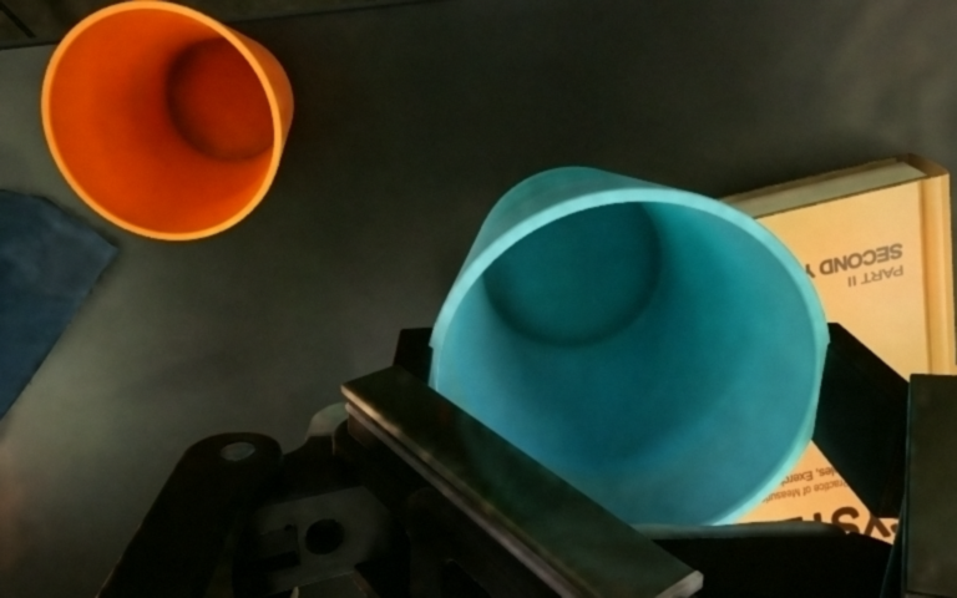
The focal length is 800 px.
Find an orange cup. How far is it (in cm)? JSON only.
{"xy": [119, 126], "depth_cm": 30.4}
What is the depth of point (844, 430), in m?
0.145
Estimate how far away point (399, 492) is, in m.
0.103
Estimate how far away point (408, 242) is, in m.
0.369
